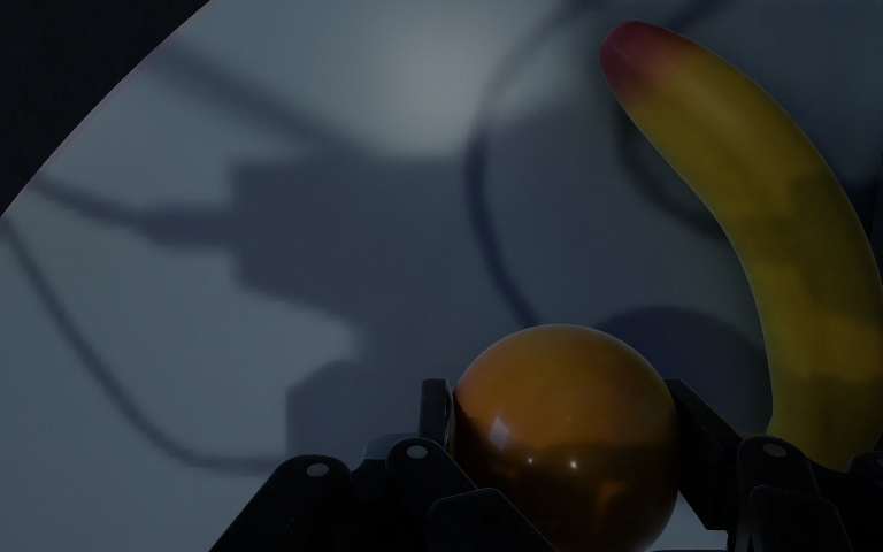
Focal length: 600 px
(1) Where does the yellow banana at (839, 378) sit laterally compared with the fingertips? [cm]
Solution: right 9.9 cm
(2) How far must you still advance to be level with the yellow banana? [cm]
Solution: 2.3 cm
